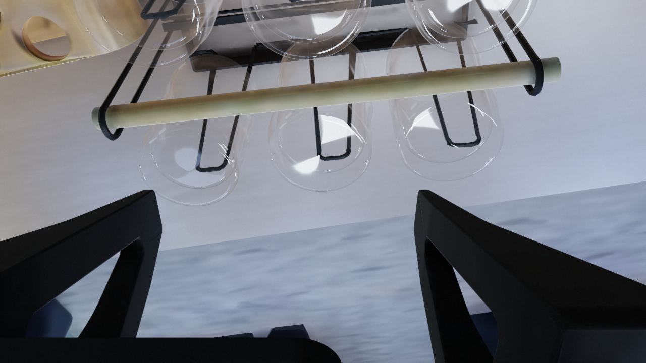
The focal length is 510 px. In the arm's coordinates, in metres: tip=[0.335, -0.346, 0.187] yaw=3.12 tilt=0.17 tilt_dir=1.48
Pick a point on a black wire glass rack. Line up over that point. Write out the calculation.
Black wire glass rack: pixel (523, 69)
Where the gripper would land: (306, 4)
Offset right in the picture ≈ 0.110 m
Offset up in the picture ≈ -0.029 m
Picture right, in the arm's axes = (cos(yaw), sin(yaw)) = (cos(3.12), sin(3.12)) = (-1.000, 0.022)
Picture up, in the arm's axes = (-sin(yaw), cos(yaw)) = (-0.022, -1.000)
Move = offset right * picture right + offset up * picture up = 0.110 * (-1.000, 0.022) + (-0.029) * (-0.022, -1.000) = (-0.109, 0.031) m
Target = tip + move = (0.335, -0.346) + (-0.109, 0.031) = (0.226, -0.315) m
Distance to move = sqrt((-0.109)^2 + 0.031^2) = 0.113 m
Lined up before moving (within 0.02 m)? 0.113 >= 0.02, so no
